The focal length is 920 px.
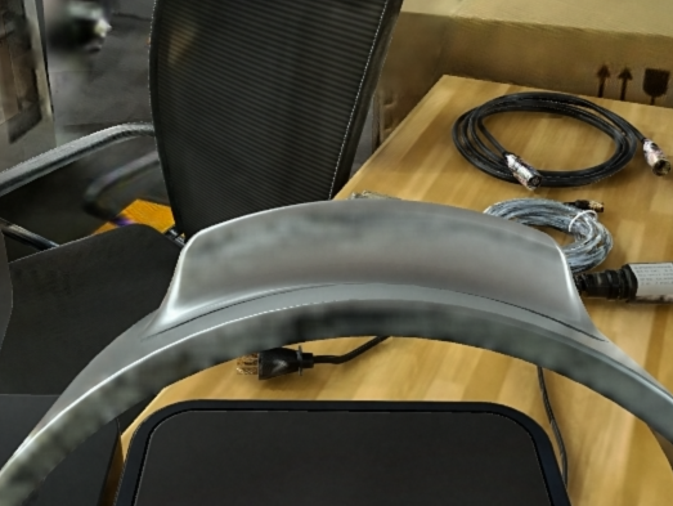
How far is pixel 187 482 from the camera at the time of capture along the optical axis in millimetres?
247

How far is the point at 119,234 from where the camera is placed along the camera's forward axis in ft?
4.743

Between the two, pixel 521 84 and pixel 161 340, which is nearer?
pixel 161 340

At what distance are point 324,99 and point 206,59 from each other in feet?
0.802

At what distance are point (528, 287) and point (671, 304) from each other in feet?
2.665

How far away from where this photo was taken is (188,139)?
1372 mm

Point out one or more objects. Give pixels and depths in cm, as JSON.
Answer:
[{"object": "black coiled cable", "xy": [557, 106], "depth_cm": 126.3}, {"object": "black cylindrical handle", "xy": [656, 285], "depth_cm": 86.0}, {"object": "black power plug cord", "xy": [291, 363], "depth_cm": 76.2}, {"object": "grey coiled cable", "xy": [530, 206], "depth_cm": 101.1}]

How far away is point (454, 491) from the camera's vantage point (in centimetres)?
24.6

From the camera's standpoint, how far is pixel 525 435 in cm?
26.5

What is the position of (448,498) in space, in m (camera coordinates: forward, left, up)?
(0.244, -0.029, -0.064)

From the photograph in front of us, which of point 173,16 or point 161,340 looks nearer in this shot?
point 161,340

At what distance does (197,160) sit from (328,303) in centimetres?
128.8

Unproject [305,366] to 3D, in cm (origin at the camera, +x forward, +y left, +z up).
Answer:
(76.8, 2.6, -9.4)

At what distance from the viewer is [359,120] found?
3.624 feet

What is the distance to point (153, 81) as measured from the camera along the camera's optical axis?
140.4 cm

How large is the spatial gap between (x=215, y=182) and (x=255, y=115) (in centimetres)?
16.1

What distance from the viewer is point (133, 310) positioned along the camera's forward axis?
125.5 cm

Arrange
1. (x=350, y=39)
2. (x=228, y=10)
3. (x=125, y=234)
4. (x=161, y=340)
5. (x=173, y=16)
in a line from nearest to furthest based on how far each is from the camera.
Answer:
(x=161, y=340) < (x=350, y=39) < (x=228, y=10) < (x=173, y=16) < (x=125, y=234)
